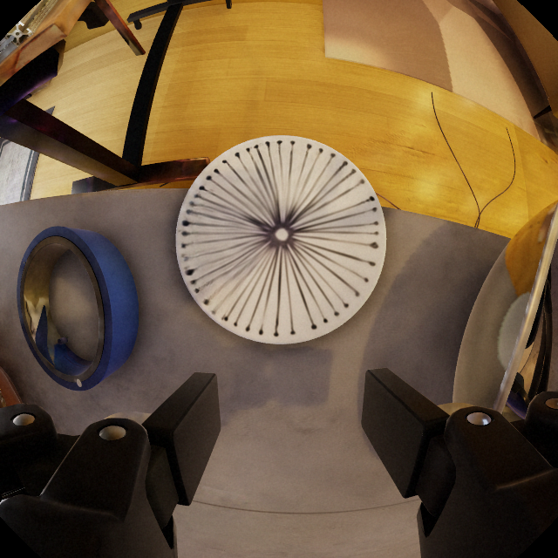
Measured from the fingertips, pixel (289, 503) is 140 millimeters away.
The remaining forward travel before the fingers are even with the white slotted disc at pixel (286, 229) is 37 millimeters.
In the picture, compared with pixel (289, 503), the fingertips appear higher.
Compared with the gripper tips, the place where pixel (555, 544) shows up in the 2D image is lower.
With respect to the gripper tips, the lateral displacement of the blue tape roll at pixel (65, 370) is 132 millimeters left.
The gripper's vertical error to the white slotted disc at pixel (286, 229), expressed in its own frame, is 63 millimeters up.
